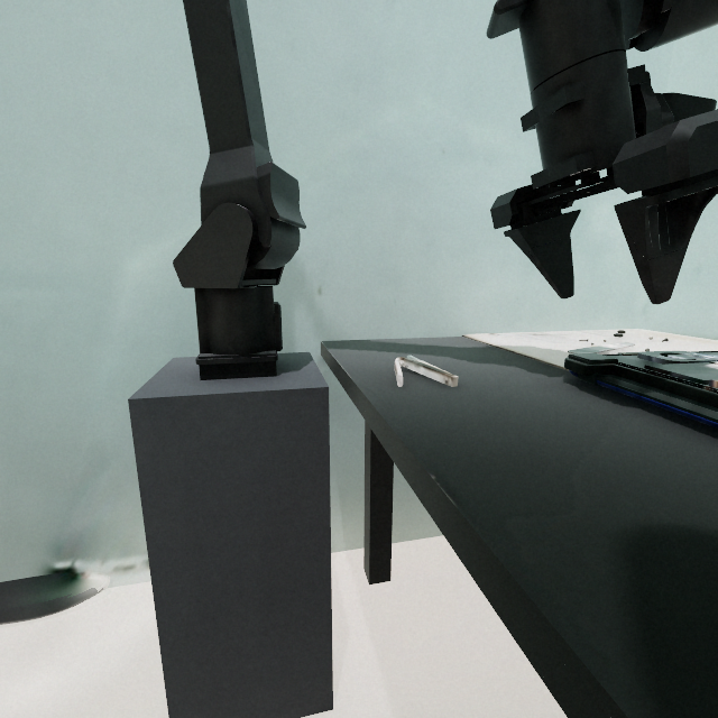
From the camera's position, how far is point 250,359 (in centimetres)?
32.1

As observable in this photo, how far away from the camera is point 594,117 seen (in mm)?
247

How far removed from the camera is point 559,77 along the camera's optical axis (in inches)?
9.79

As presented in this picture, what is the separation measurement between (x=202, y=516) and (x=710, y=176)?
0.388 metres

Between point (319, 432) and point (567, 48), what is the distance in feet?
0.992

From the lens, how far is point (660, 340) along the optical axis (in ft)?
1.619

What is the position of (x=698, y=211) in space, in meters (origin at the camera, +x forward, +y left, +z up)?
(0.229, -0.198, 0.086)

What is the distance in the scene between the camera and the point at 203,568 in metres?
0.310

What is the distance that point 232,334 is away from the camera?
1.043ft

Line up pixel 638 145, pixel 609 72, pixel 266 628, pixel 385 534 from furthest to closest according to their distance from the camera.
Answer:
pixel 385 534 > pixel 266 628 > pixel 609 72 > pixel 638 145

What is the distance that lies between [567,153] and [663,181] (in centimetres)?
7.9

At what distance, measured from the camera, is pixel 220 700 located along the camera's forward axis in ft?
1.112

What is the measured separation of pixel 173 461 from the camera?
0.940 ft

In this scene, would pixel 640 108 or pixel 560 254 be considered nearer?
pixel 640 108

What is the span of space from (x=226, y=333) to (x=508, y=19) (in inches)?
11.65

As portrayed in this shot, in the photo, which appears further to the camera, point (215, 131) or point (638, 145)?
point (215, 131)

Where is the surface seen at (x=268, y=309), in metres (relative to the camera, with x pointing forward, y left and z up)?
(0.331, 0.076, 0.042)
